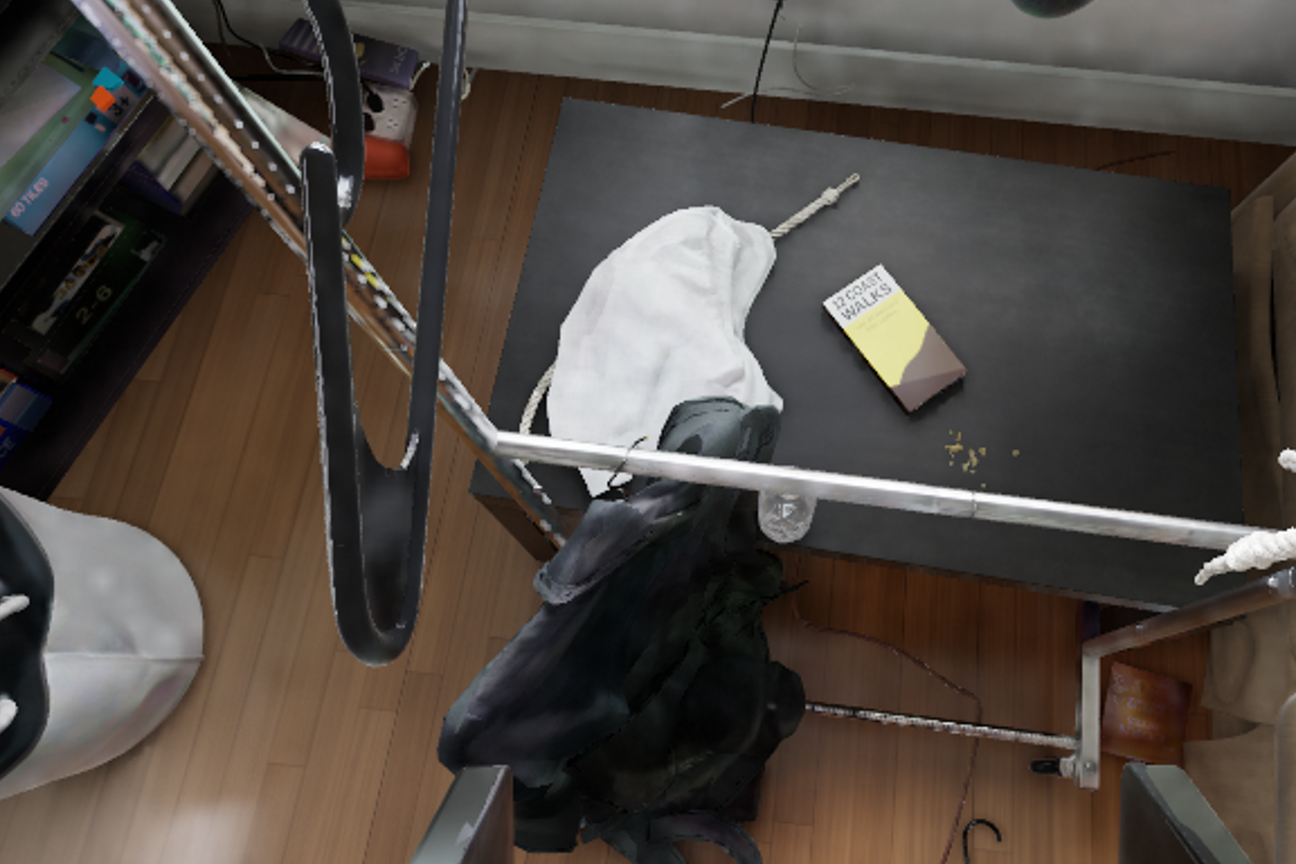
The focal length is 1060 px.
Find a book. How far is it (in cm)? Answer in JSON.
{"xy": [914, 381], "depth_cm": 127.0}
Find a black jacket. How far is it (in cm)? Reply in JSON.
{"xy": [658, 655], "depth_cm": 141.0}
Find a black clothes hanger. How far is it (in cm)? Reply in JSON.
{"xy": [331, 183], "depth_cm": 20.4}
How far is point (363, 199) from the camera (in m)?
1.896
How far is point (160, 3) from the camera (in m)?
0.358
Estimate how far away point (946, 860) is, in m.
1.492
